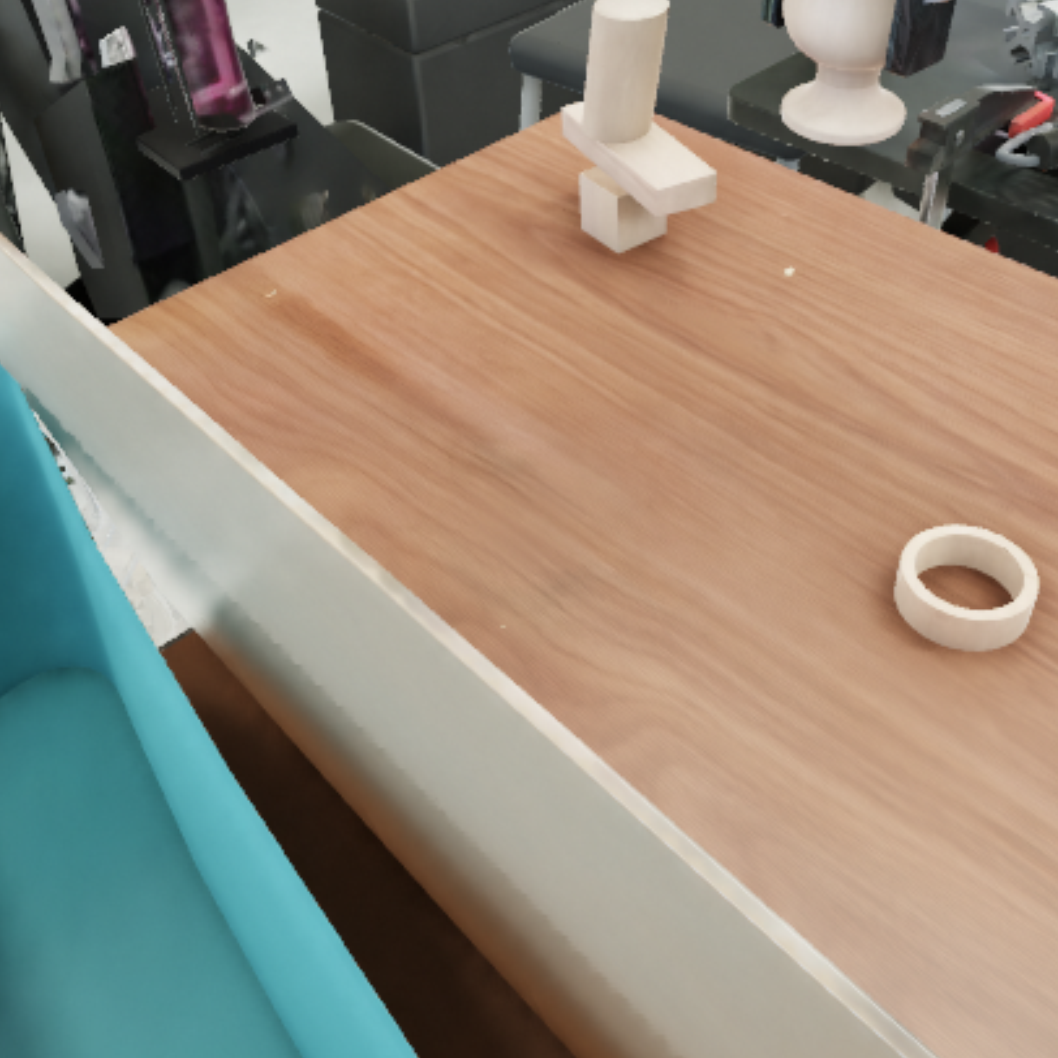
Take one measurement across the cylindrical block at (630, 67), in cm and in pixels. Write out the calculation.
Physical size ≈ 3.0 cm
Edges: (589, 63), (659, 70)
Size in the image = sqrt((659 - 589)^2 + (70 - 63)^2) = 70 px
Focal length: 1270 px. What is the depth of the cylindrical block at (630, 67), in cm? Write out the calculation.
Distance = focal length * physical size / size in the image = 1270 * 3.0 / 70 = 54.4 cm
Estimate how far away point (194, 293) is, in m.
0.572
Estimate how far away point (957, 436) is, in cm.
46.5
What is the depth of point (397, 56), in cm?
203.1
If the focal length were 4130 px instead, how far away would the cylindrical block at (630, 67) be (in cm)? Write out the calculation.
Distance = focal length * physical size / size in the image = 4130 * 3.0 / 70 = 177.0 cm
